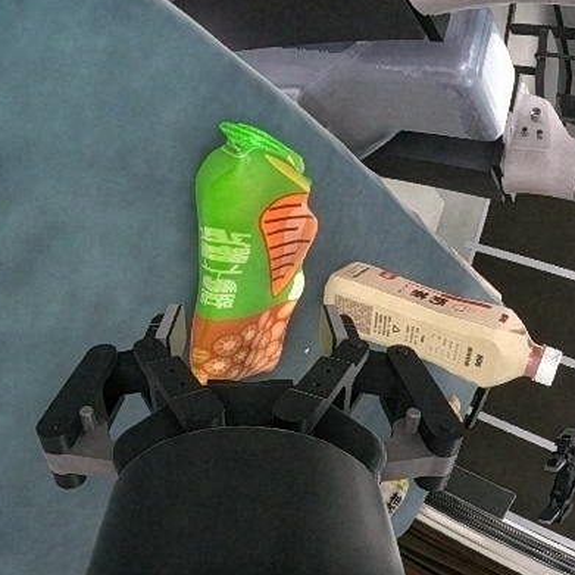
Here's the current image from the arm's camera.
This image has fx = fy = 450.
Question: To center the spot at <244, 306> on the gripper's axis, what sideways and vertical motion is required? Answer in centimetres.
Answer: 0.6 centimetres left, then 2.5 centimetres down

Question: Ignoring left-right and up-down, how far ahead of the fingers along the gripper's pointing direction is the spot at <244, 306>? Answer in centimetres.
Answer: Approximately 7.0 centimetres

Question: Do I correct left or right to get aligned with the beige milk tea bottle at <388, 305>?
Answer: Right

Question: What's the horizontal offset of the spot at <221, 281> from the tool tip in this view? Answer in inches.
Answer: 0.8 inches left

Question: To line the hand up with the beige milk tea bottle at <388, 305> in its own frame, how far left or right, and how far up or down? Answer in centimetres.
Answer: 11.5 centimetres right, then 5.7 centimetres down

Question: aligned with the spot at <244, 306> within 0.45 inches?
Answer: No

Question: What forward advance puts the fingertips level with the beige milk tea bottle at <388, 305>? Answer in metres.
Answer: Approximately 0.138 metres

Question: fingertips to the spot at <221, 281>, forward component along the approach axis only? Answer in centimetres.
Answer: Approximately 6.4 centimetres

